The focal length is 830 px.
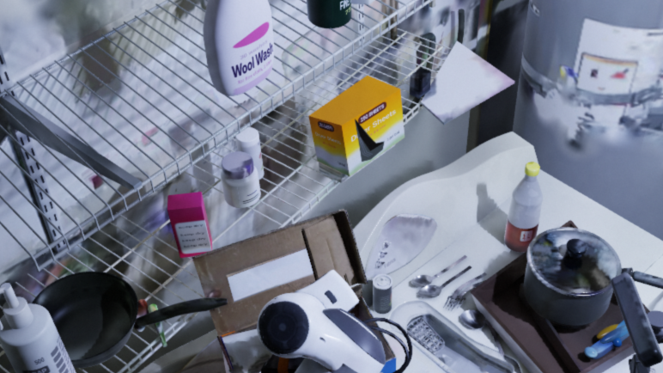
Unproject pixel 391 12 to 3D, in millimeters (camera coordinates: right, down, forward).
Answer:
(152, -443, 2103)

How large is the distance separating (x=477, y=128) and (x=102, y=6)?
6.058ft

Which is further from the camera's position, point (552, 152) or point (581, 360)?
point (552, 152)

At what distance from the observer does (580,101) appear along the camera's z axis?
7.587ft

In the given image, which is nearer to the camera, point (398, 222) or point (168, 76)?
point (168, 76)

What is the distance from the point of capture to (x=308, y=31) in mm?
1941

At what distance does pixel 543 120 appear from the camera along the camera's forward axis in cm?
246.5

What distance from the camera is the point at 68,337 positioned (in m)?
1.475

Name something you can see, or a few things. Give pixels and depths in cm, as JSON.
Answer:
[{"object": "dark pink box", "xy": [188, 232], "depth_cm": 156.5}, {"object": "black frying pan", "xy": [97, 306], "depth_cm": 152.4}, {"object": "yellow box", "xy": [372, 123], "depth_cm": 170.9}]

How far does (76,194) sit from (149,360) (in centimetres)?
58.6

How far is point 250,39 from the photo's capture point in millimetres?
1287

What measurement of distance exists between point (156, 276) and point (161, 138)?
0.361 metres

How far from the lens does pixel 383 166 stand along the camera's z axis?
8.256 ft

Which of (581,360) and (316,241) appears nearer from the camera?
(316,241)

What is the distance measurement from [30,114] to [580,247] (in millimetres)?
1094

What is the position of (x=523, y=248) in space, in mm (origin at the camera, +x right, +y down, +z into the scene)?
(458, 149, 1965)

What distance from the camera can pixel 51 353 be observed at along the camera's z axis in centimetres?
126.0

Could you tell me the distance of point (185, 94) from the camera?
5.630 ft
